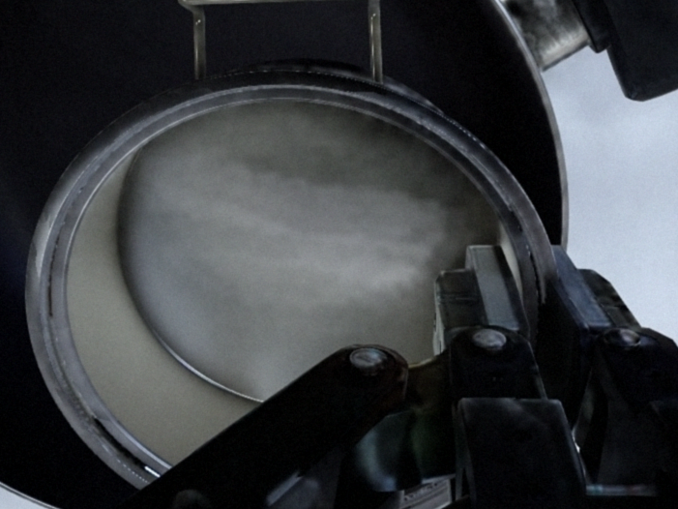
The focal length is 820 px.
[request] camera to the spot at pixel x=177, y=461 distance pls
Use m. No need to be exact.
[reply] 0.18 m
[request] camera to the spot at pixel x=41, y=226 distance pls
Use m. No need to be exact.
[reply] 0.15 m
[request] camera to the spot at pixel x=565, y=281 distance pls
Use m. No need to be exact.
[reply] 0.15 m
